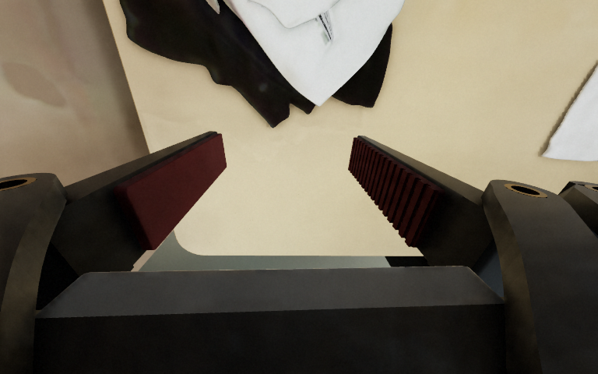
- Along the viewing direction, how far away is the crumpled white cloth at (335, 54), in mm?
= 174
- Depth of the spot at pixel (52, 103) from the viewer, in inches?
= 10.1
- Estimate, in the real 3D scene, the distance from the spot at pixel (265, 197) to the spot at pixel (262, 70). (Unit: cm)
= 19.5
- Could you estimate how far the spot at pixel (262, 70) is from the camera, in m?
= 0.205
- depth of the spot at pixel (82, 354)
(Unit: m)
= 0.015
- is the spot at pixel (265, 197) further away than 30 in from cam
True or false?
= false
